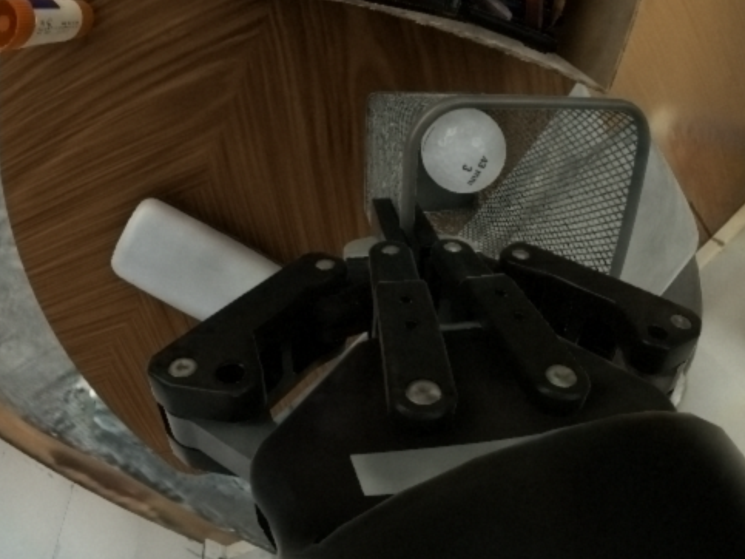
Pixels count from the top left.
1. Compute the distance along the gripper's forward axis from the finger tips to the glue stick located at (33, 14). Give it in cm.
5.9 centimetres
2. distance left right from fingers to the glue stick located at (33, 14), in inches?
left 6.3 inches
